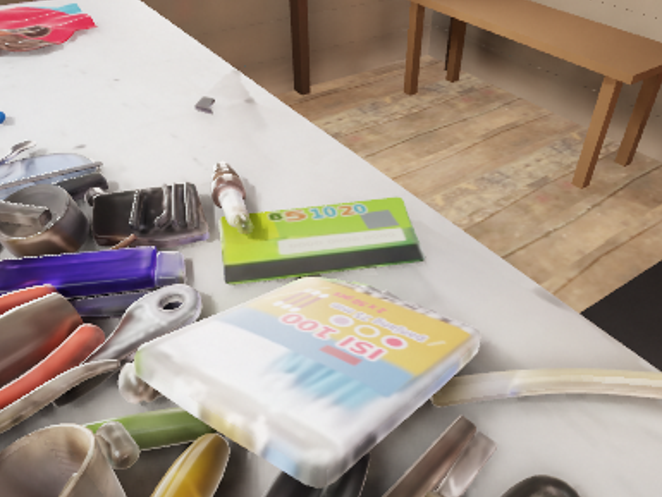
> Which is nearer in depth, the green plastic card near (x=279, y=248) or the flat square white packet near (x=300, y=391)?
The flat square white packet.
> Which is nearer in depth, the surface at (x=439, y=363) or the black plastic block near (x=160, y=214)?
The surface at (x=439, y=363).
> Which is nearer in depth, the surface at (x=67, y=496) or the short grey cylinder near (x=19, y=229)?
The surface at (x=67, y=496).
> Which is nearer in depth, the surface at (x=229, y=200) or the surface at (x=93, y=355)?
The surface at (x=93, y=355).
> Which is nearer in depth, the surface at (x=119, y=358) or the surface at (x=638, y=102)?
The surface at (x=119, y=358).
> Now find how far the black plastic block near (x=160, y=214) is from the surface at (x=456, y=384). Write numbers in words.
One hundred sixty millimetres.
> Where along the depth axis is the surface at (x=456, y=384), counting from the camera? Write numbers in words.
One hundred eighty-six millimetres.
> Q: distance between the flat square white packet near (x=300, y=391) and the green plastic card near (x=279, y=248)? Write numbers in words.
One hundred thirteen millimetres.
